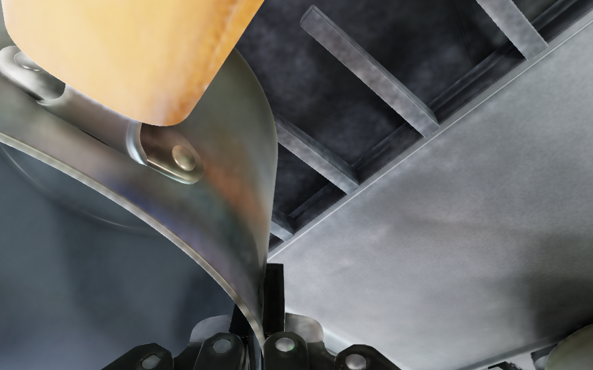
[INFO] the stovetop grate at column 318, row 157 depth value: 9 inches
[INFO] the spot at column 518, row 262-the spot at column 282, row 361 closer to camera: the spot at column 282, row 361
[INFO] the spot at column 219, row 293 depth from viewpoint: 8 inches
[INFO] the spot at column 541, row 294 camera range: 12 inches
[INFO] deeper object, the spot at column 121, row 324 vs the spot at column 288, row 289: the spot at column 288, row 289
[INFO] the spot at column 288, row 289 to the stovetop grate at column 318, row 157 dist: 5 inches
